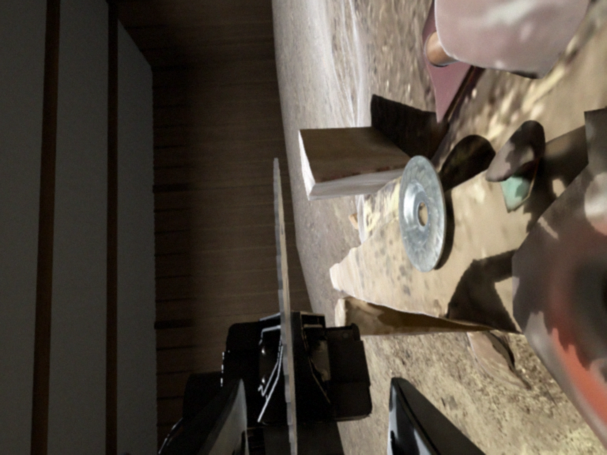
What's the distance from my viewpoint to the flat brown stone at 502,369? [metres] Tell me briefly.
The flat brown stone at 502,369 has a depth from the camera of 0.889 metres.
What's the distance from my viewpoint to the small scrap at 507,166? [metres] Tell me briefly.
The small scrap at 507,166 has a depth from the camera of 0.165 metres.
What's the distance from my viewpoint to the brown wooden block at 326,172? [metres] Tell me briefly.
The brown wooden block at 326,172 has a depth from the camera of 0.345 metres.
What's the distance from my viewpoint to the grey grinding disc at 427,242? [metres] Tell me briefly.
The grey grinding disc at 427,242 has a depth from the camera of 0.263 metres.
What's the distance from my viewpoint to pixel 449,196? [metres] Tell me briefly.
Pixel 449,196 has a depth from the camera of 0.241 metres.
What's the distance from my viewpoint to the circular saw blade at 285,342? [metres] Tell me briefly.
The circular saw blade at 285,342 has a depth from the camera of 0.091 metres.
